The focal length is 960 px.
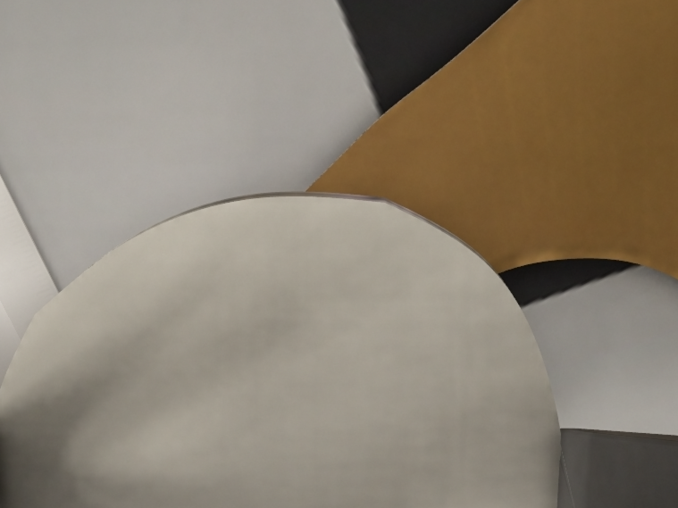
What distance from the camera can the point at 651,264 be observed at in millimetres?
169

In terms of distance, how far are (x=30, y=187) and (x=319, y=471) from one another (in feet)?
0.283

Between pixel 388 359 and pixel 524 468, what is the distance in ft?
0.072

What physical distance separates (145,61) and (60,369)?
0.233 ft

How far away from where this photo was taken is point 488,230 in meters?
0.169

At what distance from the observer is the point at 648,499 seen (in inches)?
3.35

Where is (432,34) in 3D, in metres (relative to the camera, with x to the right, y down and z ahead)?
(0.016, -0.038, 0.166)

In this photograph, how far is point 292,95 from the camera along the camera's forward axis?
0.169 metres

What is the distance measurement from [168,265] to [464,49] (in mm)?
76

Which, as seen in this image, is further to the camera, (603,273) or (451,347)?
(603,273)

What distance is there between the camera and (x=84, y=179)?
17.3cm

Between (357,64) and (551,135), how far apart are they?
0.036 meters

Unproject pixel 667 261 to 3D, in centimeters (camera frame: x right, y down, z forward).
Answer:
(5.8, 0.1, 16.9)

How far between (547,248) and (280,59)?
0.189 ft

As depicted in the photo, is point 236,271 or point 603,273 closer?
point 236,271

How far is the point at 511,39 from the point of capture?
16.1cm

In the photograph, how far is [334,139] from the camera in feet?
0.559

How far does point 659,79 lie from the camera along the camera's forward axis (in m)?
0.162

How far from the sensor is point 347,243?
111mm

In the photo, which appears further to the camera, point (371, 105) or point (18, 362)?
point (371, 105)

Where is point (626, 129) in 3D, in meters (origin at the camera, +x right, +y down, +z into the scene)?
(0.049, -0.021, 0.164)
